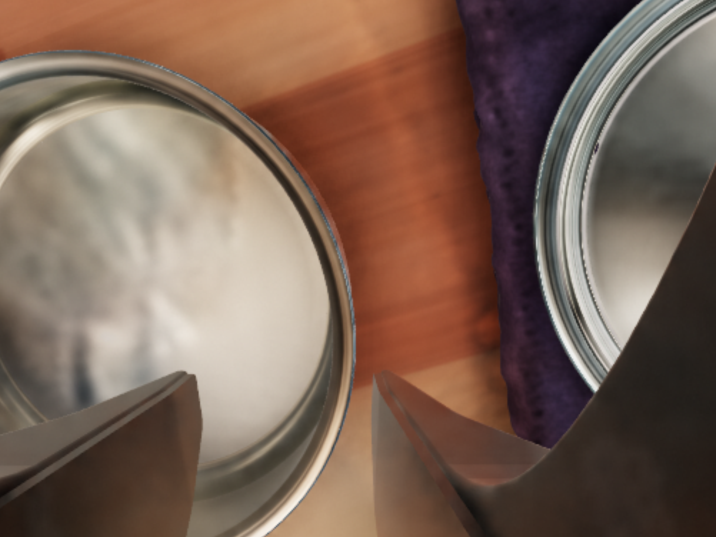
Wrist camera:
Please estimate how far pixel x=710, y=43 lies from pixel x=55, y=536. Use m. 0.127m
Can you tell if pixel x=385, y=517 is more than 0.2m away from the camera? Write 1 for yes and 0 for no. 0
How far is pixel x=529, y=336 from me, looking through this camera, in m? 0.169m
